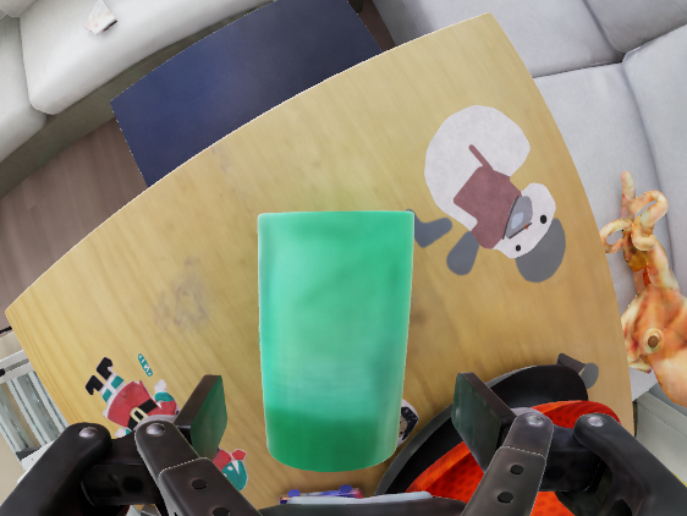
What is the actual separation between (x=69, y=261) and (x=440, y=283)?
28.6cm

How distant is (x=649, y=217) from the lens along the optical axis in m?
0.619

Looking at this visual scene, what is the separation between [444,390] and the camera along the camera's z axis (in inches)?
10.20

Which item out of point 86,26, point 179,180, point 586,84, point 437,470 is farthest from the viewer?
point 586,84

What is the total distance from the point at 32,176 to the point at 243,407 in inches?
61.14

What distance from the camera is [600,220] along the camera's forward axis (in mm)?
786

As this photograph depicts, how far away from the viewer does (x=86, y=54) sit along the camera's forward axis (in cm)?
67.4

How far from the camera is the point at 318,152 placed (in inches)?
9.19

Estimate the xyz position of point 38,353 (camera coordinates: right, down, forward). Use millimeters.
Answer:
(-274, 85, 236)

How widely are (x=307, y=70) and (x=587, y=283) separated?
673 mm

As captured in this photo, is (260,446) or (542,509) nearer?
(542,509)

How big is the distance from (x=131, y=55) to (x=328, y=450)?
103.3 cm

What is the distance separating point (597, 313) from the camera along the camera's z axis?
0.856ft

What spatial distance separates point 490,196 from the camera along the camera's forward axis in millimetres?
244

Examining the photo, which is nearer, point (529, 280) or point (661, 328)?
point (529, 280)

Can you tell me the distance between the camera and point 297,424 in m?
0.168

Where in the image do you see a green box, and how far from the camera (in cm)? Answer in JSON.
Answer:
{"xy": [357, 301], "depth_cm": 15.9}

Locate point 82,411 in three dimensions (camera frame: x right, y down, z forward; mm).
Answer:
(-232, 138, 244)
